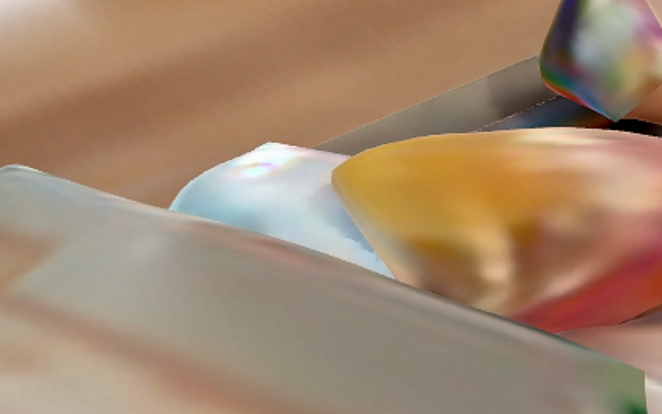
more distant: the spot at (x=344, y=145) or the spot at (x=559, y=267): the spot at (x=344, y=145)
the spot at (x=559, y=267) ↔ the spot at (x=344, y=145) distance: 5 in
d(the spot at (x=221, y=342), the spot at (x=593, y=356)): 3 in
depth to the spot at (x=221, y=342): 13 in
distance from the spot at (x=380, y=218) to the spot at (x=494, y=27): 7 in
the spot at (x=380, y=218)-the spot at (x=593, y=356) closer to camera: the spot at (x=593, y=356)
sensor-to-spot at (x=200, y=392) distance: 12 in
